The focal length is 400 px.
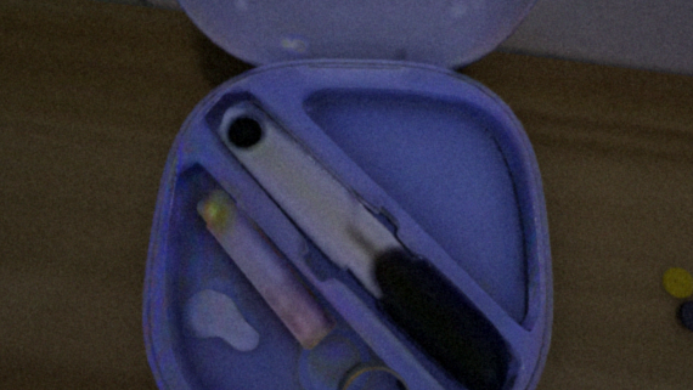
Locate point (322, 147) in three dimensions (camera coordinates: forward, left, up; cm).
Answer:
(12.6, 0.7, 1.5)

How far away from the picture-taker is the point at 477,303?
11.1 centimetres

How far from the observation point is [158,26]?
19.0cm

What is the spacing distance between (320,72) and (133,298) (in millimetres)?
113

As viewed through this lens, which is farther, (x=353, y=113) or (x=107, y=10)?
(x=107, y=10)

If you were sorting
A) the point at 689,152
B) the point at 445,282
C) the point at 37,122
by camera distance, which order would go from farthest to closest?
the point at 37,122 > the point at 689,152 > the point at 445,282

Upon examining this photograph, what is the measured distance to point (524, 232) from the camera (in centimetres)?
12.4

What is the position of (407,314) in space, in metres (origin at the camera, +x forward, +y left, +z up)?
(0.110, -0.017, -0.033)

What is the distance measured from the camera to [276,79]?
5.22 inches

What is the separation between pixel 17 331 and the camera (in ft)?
0.52

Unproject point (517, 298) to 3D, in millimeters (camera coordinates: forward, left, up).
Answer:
(119, -53, -32)

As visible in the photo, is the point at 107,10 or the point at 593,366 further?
the point at 107,10

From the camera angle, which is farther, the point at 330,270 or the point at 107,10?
the point at 107,10

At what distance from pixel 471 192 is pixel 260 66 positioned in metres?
0.08

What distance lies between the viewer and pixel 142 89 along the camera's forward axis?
0.18 meters

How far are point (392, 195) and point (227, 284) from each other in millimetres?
59

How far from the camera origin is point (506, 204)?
126 mm

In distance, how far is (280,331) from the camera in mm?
121

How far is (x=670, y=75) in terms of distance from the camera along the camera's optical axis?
0.555 ft

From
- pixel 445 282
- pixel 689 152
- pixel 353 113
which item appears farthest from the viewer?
pixel 689 152

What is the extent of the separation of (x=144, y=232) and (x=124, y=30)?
9.7 cm

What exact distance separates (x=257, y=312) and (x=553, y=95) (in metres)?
0.15

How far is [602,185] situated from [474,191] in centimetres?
7.2
